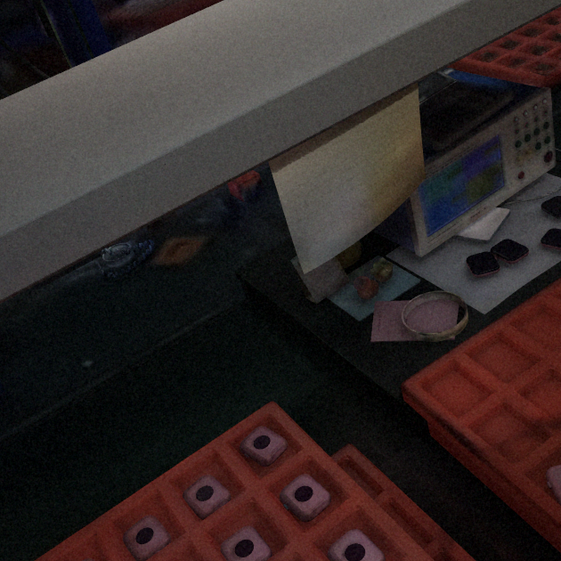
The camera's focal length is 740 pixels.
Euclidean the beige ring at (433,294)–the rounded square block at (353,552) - 43 centimetres
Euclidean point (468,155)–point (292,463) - 52 centimetres
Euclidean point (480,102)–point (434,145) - 12 centimetres
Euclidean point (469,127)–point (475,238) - 16 centimetres
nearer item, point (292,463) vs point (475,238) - point (292,463)
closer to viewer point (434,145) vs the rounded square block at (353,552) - the rounded square block at (353,552)
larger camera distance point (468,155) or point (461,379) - point (468,155)
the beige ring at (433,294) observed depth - 99 centimetres
